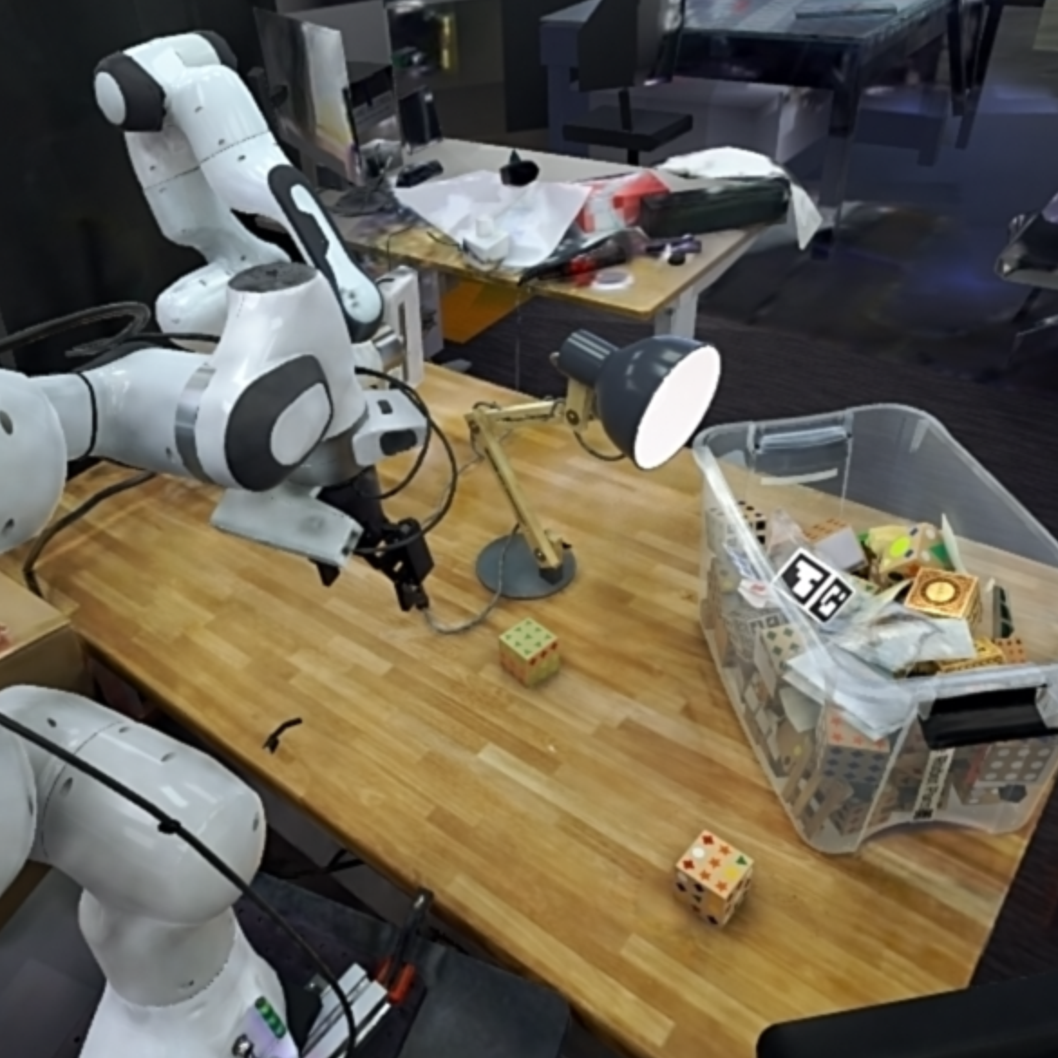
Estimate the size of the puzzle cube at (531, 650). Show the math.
True size ≈ 8.1 cm
Opposite edges: (505, 669), (554, 635)
Size in the image = √((554 - 505)² + (669 - 635)²) = 60 px
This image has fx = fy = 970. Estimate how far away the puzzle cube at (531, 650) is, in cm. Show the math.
Distance = focal length × true size / size in the image = 970 × 8.1 / 60 = 130.9 cm
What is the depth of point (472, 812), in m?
1.133
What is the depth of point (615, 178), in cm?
232.1
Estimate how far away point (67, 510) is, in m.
1.719
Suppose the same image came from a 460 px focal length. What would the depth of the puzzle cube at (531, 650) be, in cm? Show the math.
Distance = focal length × true size / size in the image = 460 × 8.1 / 60 = 62.1 cm
